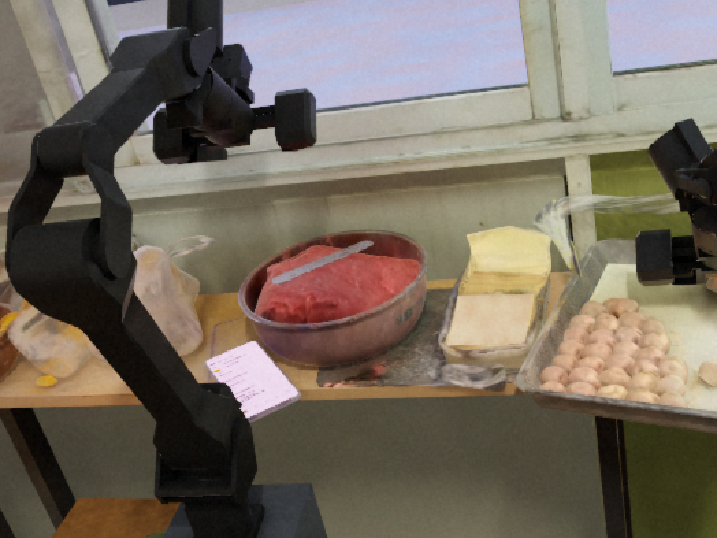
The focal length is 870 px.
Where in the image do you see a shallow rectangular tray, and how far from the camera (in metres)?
[532, 368], 0.955 metres

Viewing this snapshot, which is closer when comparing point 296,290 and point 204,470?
point 204,470

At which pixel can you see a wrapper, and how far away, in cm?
(505, 326), 102.0 cm

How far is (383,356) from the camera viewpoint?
3.550 feet

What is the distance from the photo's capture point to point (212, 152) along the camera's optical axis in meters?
1.029

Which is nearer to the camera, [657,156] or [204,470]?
[204,470]

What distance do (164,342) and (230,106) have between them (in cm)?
28.2

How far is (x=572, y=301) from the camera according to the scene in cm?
106.7

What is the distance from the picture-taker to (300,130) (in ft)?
3.064

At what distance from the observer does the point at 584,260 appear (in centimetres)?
111.9

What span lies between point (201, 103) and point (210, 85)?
1.9 cm

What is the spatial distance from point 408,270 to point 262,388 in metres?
0.238

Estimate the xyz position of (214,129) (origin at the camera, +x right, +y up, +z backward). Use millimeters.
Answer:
(-150, 145, -907)

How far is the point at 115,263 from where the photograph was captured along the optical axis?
2.071 feet

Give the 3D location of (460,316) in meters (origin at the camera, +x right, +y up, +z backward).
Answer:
(0.123, -0.058, -1.053)

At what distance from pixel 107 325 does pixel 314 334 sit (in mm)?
388

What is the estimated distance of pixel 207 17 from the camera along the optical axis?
872mm

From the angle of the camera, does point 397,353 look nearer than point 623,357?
No

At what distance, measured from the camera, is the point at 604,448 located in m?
1.065
